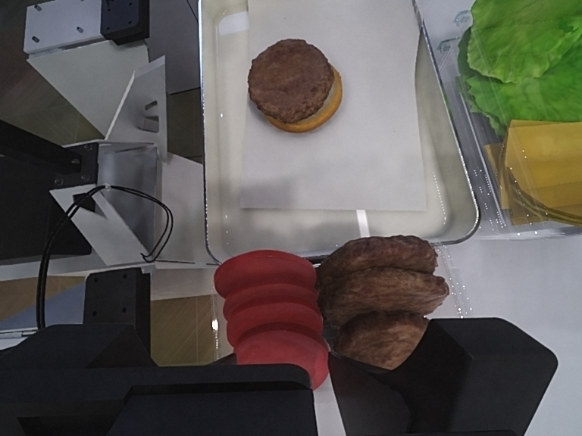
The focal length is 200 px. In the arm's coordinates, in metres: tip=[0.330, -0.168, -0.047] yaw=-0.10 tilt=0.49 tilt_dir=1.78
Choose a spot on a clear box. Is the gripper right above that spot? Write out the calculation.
Clear box: pixel (493, 191)
Going straight down, the gripper lands at: (287, 342)
Gap right in the image: about 0.167 m
Gap up in the image: about 0.118 m
Image right, in the arm's axes = (cos(yaw), sin(yaw)) = (cos(-0.10), sin(-0.10)) = (0.995, -0.100)
Image up, in the arm's axes = (-sin(yaw), cos(yaw)) = (0.100, 0.995)
Move = gap right * image right + gap up * image up = 0.167 * (0.995, -0.100) + 0.118 * (0.100, 0.995) = (0.178, 0.101) m
New position = tip + move = (0.330, -0.168) + (0.178, 0.101) = (0.508, -0.067) m
Distance to move = sqrt(0.178^2 + 0.101^2) = 0.205 m
Lined up (within 0.02 m)? 0.205 >= 0.02, so no
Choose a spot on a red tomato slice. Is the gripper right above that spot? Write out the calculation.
Red tomato slice: pixel (306, 312)
Going straight down, the gripper lands at: (287, 342)
Gap right in the image: about 0.016 m
Gap up in the image: about 0.024 m
Image right, in the arm's axes = (cos(yaw), sin(yaw)) = (cos(-0.10), sin(-0.10)) = (0.995, -0.100)
Image up, in the arm's axes = (-sin(yaw), cos(yaw)) = (0.100, 0.995)
Move = gap right * image right + gap up * image up = 0.016 * (0.995, -0.100) + 0.024 * (0.100, 0.995) = (0.018, 0.022) m
New position = tip + move = (0.330, -0.168) + (0.018, 0.022) = (0.348, -0.146) m
Distance to move = sqrt(0.018^2 + 0.022^2) = 0.028 m
Lined up (within 0.02 m)? 0.028 >= 0.02, so no
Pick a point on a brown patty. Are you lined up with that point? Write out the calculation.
Brown patty: pixel (334, 298)
Going straight down, the gripper lands at: (287, 342)
Gap right in the image: about 0.036 m
Gap up in the image: about 0.038 m
Image right, in the arm's axes = (cos(yaw), sin(yaw)) = (cos(-0.10), sin(-0.10)) = (0.995, -0.100)
Image up, in the arm's axes = (-sin(yaw), cos(yaw)) = (0.100, 0.995)
Move = gap right * image right + gap up * image up = 0.036 * (0.995, -0.100) + 0.038 * (0.100, 0.995) = (0.040, 0.034) m
New position = tip + move = (0.330, -0.168) + (0.040, 0.034) = (0.370, -0.134) m
Distance to move = sqrt(0.040^2 + 0.034^2) = 0.052 m
Lined up (within 0.02 m)? 0.052 >= 0.02, so no
